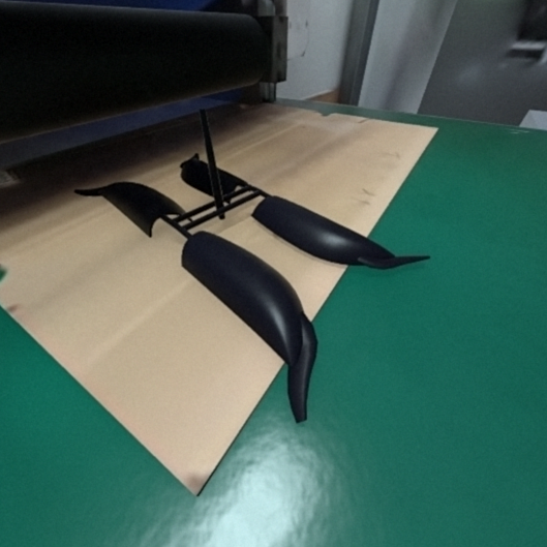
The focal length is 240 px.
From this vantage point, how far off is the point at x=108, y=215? Approx. 19.2 cm
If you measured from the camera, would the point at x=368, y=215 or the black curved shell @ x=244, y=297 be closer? The black curved shell @ x=244, y=297
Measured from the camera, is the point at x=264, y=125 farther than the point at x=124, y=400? Yes
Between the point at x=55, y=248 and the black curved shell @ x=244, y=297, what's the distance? Approx. 14.4 cm
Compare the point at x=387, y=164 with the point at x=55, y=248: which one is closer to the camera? The point at x=55, y=248
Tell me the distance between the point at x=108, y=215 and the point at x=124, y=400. Approx. 15.5 cm
